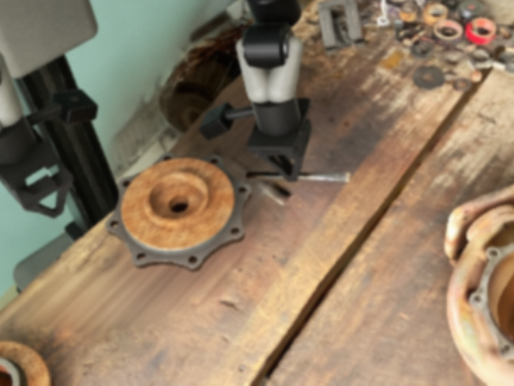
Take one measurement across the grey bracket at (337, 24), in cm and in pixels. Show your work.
Physical size ≈ 6.9 cm
Edges: (321, 28), (360, 21)
Size in pixels = √((360 − 321)² + (28 − 21)²) = 40 px
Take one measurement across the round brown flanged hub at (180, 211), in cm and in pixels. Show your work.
Physical size ≈ 17.3 cm
Edges: (116, 207), (242, 216)
Size in pixels = √((242 − 116)² + (216 − 207)²) = 126 px
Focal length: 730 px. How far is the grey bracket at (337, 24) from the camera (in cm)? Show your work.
Depth = focal length × physical size ÷ size in pixels = 730 × 6.9 ÷ 40 = 125.9 cm
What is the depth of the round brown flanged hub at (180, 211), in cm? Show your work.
Depth = focal length × physical size ÷ size in pixels = 730 × 17.3 ÷ 126 = 100.2 cm
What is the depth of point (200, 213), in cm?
94.9
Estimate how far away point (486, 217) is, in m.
0.92
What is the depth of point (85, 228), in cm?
169.4
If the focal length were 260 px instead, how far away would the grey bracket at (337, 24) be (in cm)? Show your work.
Depth = focal length × physical size ÷ size in pixels = 260 × 6.9 ÷ 40 = 44.9 cm
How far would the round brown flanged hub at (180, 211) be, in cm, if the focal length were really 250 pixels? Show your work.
Depth = focal length × physical size ÷ size in pixels = 250 × 17.3 ÷ 126 = 34.3 cm
